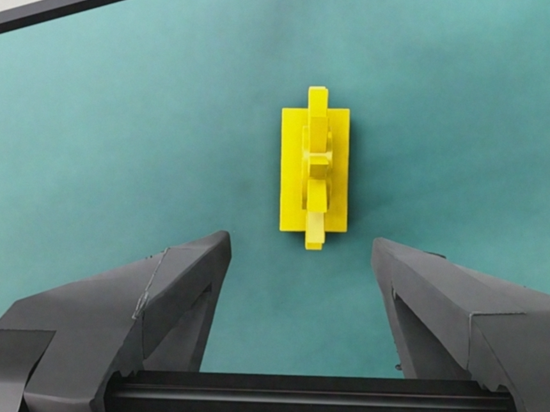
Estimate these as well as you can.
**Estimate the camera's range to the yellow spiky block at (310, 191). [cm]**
It's about 15.7 centimetres away.

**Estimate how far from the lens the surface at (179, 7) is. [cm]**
Depth: 20.3 centimetres.

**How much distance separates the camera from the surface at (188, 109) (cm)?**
Depth: 20.4 centimetres.

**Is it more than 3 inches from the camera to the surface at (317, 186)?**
Yes

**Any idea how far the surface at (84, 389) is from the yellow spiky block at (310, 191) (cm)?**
It's about 10.1 centimetres.

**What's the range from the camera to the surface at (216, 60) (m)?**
I'd estimate 0.203 metres.

